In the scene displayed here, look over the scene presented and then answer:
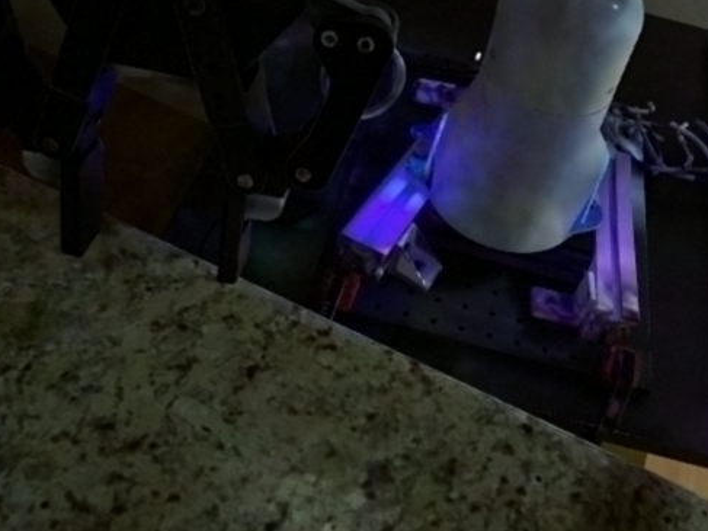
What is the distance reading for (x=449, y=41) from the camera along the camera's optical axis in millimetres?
1035

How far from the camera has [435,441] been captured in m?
0.51

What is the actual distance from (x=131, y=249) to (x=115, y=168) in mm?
1327

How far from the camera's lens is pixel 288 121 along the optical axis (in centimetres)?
88.3

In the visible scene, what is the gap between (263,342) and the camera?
546 mm

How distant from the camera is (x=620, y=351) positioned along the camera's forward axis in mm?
707

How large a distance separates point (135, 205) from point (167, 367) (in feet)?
4.30

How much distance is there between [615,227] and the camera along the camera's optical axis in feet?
2.54

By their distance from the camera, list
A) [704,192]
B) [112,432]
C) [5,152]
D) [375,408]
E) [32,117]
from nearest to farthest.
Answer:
[32,117]
[112,432]
[375,408]
[704,192]
[5,152]

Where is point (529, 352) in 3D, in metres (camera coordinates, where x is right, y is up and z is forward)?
(0.152, -0.075, 0.701)

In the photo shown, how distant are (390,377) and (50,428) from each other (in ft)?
0.67

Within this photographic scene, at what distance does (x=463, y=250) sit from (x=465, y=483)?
0.999 feet

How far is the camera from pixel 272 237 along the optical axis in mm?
767

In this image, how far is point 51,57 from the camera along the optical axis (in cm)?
206.7

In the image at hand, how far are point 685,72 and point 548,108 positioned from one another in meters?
0.56

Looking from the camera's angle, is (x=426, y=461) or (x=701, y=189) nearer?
(x=426, y=461)

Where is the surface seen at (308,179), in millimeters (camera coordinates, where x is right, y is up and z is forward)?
(-14, 27, 261)

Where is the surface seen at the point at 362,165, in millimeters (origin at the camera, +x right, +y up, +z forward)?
(9, 102, 833)

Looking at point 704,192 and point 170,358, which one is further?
point 704,192

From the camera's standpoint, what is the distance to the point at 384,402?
52.7cm

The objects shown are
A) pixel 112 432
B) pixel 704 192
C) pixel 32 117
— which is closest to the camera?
pixel 32 117

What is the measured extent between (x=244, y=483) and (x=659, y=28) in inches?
37.47

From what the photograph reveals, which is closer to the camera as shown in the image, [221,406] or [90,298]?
[221,406]
